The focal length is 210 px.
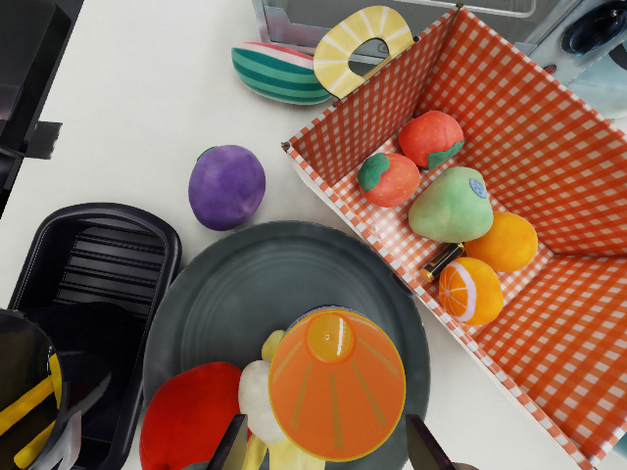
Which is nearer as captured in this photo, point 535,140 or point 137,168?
point 535,140

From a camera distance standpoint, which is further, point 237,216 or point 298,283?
point 298,283

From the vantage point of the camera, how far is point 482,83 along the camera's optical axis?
180 millimetres

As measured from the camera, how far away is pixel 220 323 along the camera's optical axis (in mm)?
223

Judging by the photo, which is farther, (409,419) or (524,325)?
(524,325)

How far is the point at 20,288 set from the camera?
207 millimetres

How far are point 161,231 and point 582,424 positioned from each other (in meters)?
0.346

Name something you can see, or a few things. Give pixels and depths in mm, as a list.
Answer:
- strawberry plush toy [432,139]: 196 mm
- red plushy [392,171]: 187 mm
- watermelon slice plushy [263,70]: 226 mm
- orange cup [335,416]: 142 mm
- purple round plushy [240,178]: 190 mm
- green plushy [458,209]: 172 mm

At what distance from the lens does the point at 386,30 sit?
0.510 ft

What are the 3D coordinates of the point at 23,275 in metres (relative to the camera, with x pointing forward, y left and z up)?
(0.209, 0.283, -0.040)

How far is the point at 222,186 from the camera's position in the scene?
0.606 feet

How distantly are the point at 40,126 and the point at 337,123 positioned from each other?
1.252ft

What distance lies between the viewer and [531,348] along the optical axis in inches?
6.85

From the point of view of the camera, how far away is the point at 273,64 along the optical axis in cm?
22.0

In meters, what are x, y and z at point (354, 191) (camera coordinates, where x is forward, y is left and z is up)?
(0.233, -0.044, 0.048)

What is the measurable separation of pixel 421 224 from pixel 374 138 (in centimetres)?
9.9

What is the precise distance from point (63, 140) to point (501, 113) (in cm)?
48.0

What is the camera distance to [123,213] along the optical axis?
21.7cm
